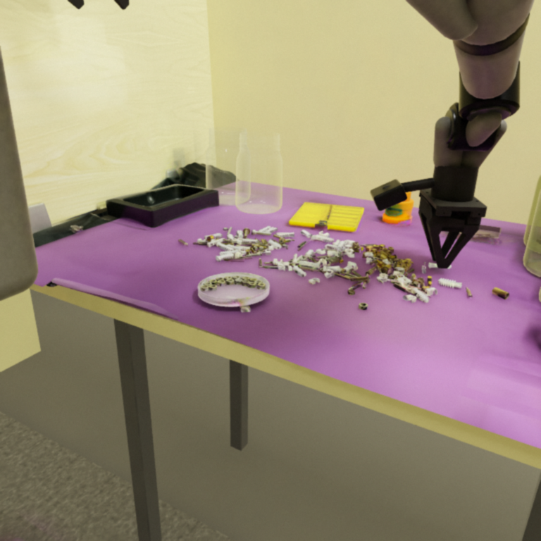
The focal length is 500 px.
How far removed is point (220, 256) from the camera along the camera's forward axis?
73.9cm

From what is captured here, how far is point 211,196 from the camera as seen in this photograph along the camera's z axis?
0.990 meters

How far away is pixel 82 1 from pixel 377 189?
1.743 feet

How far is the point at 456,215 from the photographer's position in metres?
0.683

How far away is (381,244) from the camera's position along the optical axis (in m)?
0.800

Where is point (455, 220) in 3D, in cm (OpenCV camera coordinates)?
(24.7, -6.7, 66.6)

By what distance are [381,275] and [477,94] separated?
25.9 cm

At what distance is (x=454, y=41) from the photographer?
1.439 feet

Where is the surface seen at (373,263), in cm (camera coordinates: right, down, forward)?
(15.2, -1.1, 73.4)

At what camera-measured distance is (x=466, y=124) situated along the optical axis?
597mm

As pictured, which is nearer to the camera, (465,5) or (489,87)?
(465,5)

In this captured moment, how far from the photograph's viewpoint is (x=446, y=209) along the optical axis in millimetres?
645

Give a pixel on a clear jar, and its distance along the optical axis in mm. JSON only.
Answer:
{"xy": [256, 153], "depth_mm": 921}

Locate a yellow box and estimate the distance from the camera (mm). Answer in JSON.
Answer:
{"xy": [337, 213], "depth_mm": 948}

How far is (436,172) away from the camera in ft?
2.202

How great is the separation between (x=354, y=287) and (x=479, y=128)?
24.0cm

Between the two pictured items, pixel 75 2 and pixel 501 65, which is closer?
pixel 501 65

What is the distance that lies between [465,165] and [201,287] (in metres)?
0.380

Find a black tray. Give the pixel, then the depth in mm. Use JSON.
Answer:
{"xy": [146, 205], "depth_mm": 984}

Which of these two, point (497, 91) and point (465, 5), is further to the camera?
point (497, 91)
